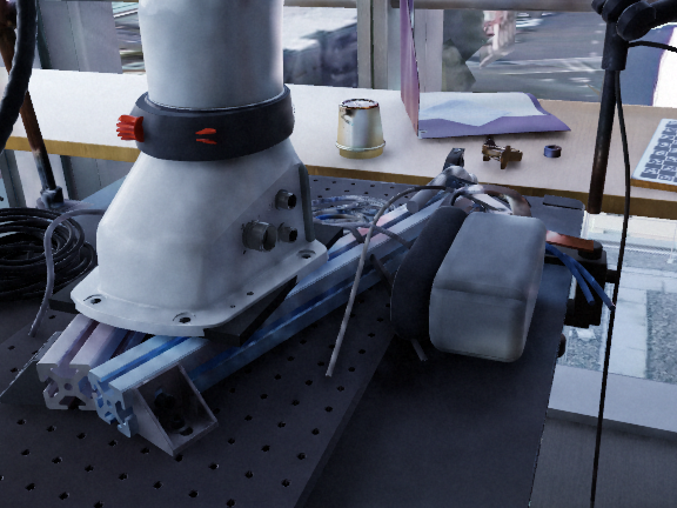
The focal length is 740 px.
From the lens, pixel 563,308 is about 26.1 in away.
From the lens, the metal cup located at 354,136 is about 41.3 in away.
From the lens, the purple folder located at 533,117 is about 47.4 in away.
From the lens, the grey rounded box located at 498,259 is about 23.1 in away.
